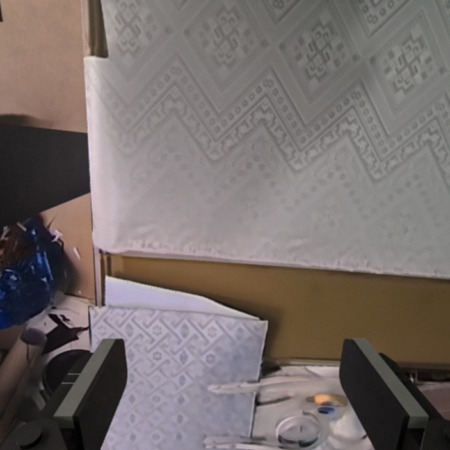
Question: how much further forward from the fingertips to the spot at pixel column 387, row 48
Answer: approximately 11.4 inches

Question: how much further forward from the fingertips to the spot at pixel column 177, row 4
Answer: approximately 11.0 inches

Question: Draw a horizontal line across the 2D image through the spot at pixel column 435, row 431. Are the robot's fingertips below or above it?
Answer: above

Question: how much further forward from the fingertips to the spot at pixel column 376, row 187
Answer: approximately 11.7 inches

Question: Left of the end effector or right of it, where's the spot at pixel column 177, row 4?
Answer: left

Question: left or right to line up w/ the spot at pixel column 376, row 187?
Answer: right

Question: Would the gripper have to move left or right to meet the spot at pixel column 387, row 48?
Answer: right

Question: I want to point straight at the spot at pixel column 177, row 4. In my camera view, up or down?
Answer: up

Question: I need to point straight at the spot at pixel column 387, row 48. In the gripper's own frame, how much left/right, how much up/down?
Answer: right by 7.6 inches / up by 7.8 inches

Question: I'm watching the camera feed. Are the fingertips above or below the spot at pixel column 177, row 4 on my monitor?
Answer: below

